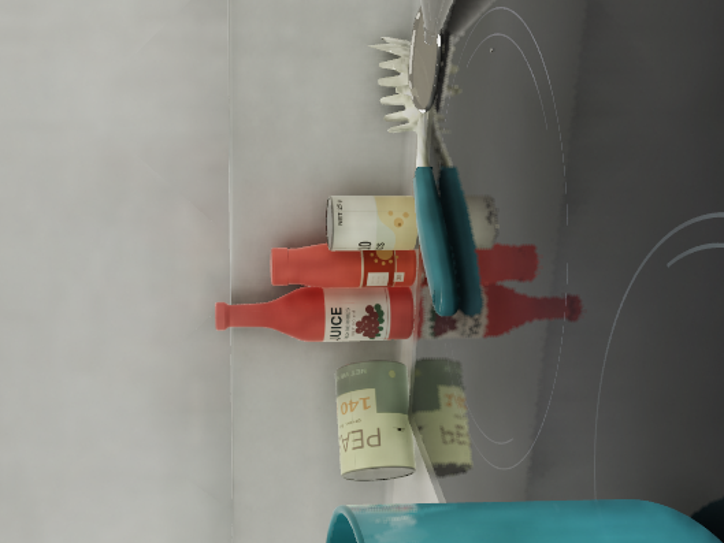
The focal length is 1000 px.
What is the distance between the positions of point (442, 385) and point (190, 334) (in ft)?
0.610

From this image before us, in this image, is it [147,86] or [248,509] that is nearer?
[147,86]

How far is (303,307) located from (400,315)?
0.176ft

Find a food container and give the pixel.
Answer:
[392,216]

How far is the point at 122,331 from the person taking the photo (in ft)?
1.916

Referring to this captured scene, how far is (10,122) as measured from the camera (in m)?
0.530

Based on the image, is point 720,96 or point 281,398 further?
point 281,398

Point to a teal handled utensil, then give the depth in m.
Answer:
(438, 286), 0.433 m

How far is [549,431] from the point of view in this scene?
0.321 metres

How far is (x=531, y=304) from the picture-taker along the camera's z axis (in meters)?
0.337

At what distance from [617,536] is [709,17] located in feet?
0.366

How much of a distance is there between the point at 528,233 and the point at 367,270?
207mm

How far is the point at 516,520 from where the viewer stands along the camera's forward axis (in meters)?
0.200

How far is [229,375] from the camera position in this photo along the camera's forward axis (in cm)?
60.5

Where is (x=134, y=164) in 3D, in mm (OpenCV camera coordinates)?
(-124, -58, 549)

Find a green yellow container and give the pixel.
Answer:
(372, 413)

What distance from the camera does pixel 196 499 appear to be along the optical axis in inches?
24.97

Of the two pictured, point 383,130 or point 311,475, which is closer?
point 383,130

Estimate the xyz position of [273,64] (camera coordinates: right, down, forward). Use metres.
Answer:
(-0.046, -0.108, 0.523)

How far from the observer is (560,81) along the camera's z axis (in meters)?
0.306
